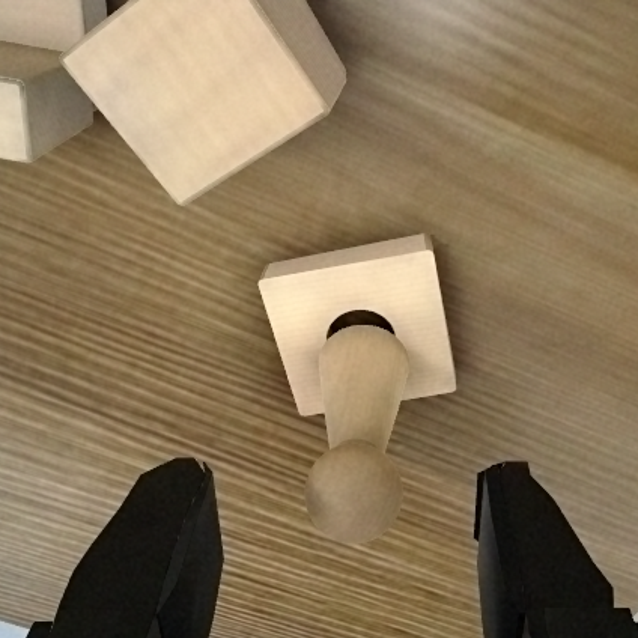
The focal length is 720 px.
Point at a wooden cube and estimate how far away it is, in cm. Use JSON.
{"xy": [158, 54], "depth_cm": 10.9}
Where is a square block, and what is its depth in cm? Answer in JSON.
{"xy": [295, 324], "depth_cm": 18.8}
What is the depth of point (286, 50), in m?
0.109
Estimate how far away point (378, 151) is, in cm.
17.6
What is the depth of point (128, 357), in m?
0.206
